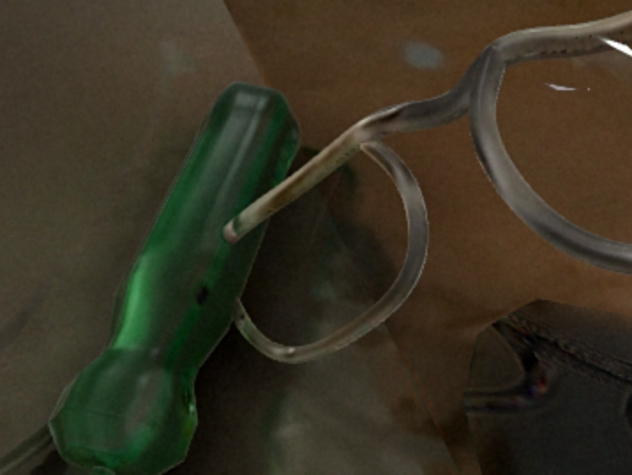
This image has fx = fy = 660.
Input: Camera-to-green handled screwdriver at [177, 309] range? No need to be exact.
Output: 0.13 m
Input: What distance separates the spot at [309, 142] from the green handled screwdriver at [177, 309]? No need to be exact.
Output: 0.09 m
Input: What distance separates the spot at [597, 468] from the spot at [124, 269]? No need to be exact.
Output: 0.12 m
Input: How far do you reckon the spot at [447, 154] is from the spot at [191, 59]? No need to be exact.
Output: 0.09 m
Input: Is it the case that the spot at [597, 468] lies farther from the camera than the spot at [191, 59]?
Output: No
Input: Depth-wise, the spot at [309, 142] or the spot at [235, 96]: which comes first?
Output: The spot at [235, 96]
